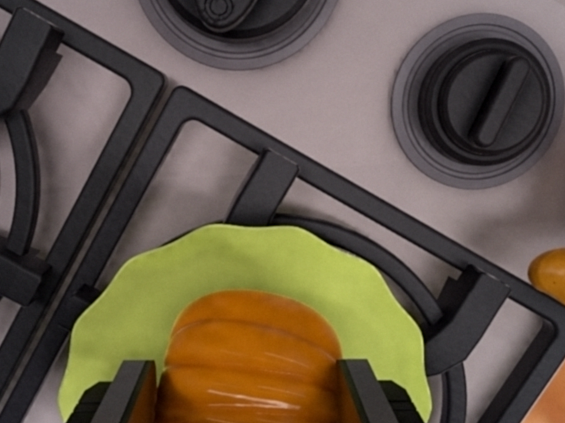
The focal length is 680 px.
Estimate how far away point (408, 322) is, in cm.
18.8
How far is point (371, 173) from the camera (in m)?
0.212
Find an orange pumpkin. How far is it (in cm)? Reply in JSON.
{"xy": [254, 398], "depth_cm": 14.1}
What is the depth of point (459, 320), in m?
0.199
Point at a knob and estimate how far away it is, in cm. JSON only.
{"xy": [500, 75], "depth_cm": 18.6}
